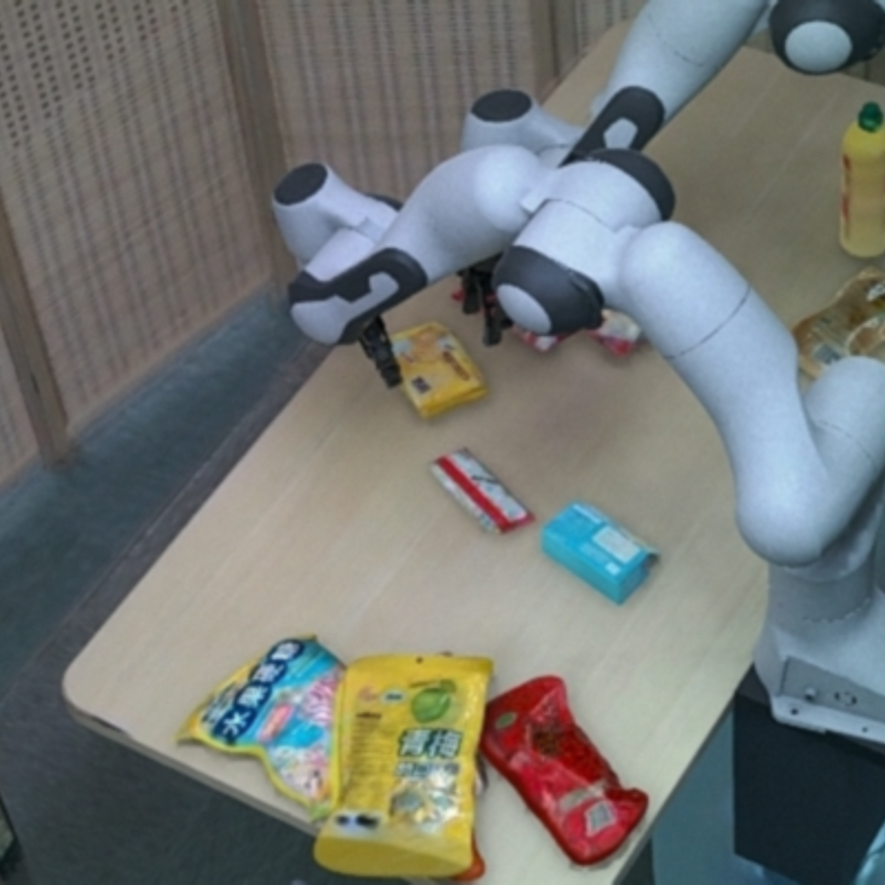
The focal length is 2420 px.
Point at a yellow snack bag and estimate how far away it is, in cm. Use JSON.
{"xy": [408, 746], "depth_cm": 261.9}
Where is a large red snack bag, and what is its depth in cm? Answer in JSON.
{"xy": [587, 786], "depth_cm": 257.2}
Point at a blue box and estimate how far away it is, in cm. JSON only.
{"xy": [576, 545], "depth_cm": 279.8}
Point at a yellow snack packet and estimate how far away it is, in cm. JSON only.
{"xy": [423, 372], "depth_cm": 303.2}
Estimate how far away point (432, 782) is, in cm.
258.9
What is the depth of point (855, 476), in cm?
237.5
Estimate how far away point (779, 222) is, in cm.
317.5
